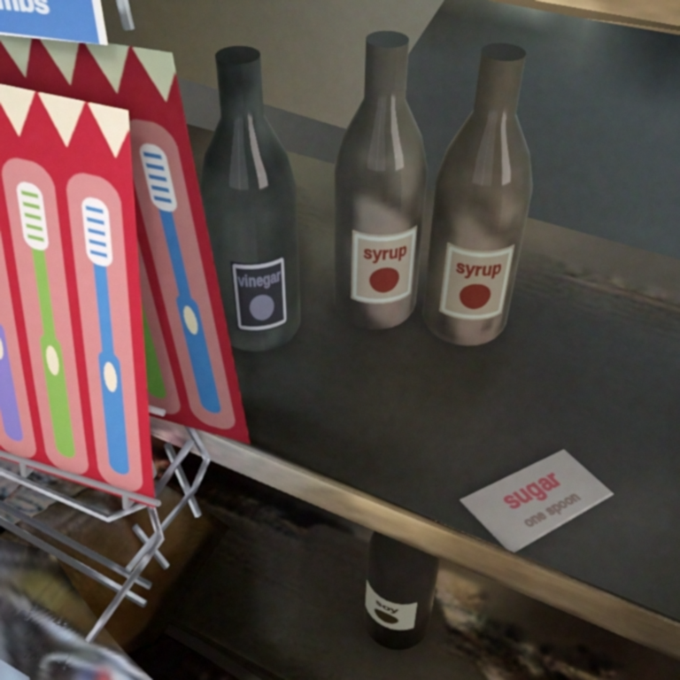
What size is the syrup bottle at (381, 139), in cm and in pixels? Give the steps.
Physical size ≈ 19.1 cm
Endpoints: (379, 329), (383, 31)
Size in the image = sqrt((383 - 379)^2 + (329 - 31)^2) = 298 px
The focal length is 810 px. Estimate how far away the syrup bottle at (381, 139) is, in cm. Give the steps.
Depth = focal length * physical size / size in the image = 810 * 19.1 / 298 = 51.9 cm
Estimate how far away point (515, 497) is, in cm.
44.8
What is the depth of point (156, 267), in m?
0.39
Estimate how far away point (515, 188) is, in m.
0.47
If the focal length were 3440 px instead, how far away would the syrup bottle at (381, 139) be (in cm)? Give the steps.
Depth = focal length * physical size / size in the image = 3440 * 19.1 / 298 = 220.5 cm
